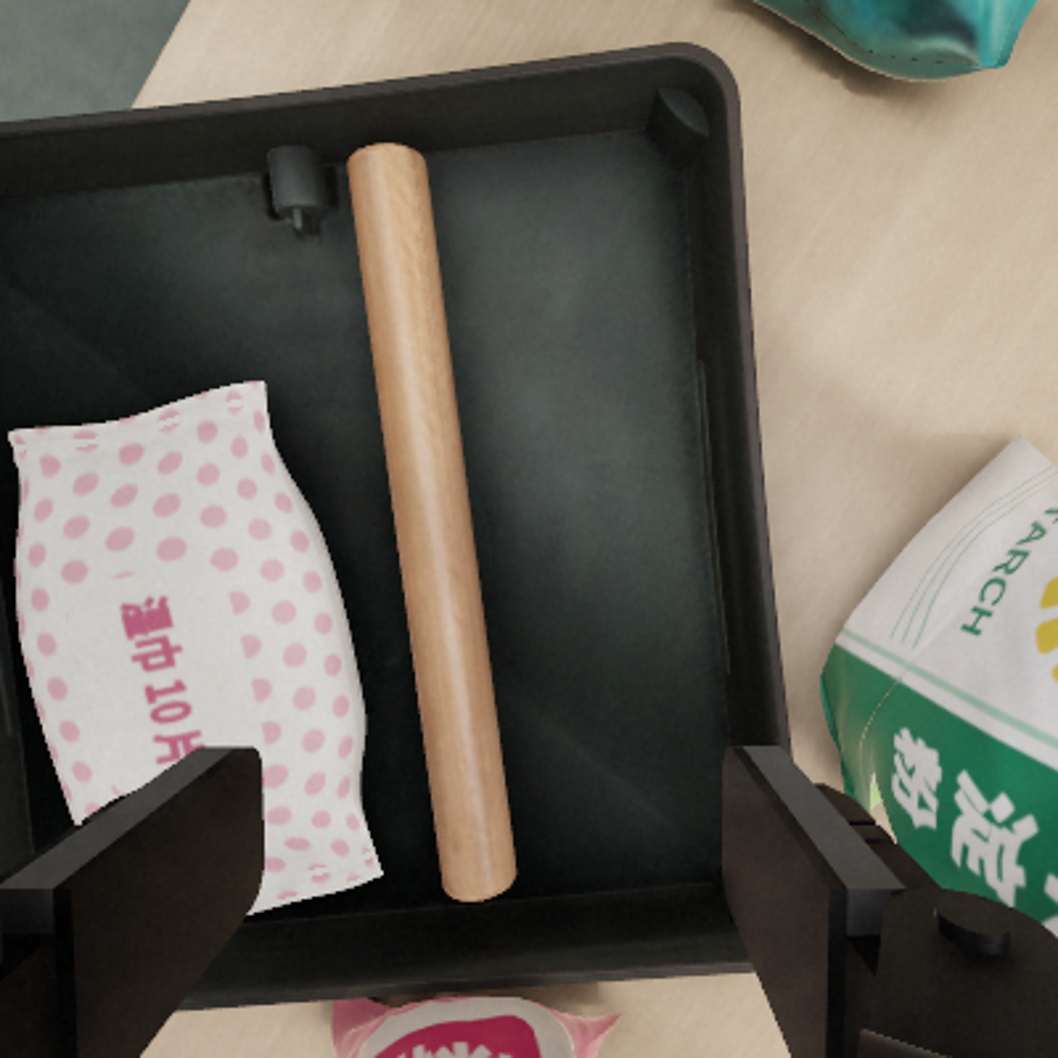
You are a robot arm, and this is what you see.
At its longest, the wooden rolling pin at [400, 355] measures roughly 239 mm.
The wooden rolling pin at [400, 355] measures 23 mm across.
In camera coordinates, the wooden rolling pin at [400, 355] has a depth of 218 mm.
